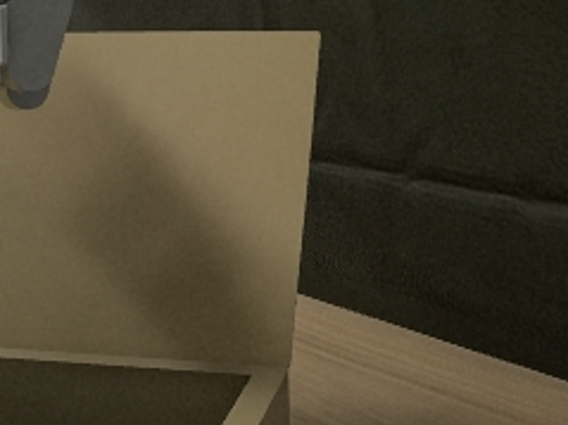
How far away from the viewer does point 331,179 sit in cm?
80.3

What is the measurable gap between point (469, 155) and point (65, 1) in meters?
0.335

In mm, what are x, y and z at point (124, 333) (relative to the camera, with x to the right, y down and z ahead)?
(-64, 49, 506)

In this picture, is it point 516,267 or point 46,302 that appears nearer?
point 46,302

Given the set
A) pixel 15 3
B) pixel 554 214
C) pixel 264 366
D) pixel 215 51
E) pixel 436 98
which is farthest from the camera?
pixel 436 98

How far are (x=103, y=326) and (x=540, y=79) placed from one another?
0.275 metres

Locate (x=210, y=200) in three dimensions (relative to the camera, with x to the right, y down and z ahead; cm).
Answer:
(-3.0, -0.5, 51.8)

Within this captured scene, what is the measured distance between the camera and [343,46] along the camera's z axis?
761 millimetres

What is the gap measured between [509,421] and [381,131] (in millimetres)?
216

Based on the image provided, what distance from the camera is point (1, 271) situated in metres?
0.524

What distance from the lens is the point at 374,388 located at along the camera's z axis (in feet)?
2.103

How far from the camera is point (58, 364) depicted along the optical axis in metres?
0.508

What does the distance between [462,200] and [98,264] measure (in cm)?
26.6

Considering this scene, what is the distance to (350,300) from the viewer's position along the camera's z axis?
2.687 feet

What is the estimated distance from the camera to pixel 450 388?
641 millimetres

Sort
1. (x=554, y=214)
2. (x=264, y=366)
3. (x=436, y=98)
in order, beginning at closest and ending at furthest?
(x=264, y=366)
(x=554, y=214)
(x=436, y=98)

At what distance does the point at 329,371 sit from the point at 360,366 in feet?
0.058

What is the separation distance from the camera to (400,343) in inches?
27.72

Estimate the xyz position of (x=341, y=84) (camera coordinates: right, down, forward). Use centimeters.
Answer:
(3.4, -7.7, 77.1)

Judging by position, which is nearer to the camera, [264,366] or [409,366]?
[264,366]

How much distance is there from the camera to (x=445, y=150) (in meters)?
0.717

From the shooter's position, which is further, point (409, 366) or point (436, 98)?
point (436, 98)

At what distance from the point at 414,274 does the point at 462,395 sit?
142mm
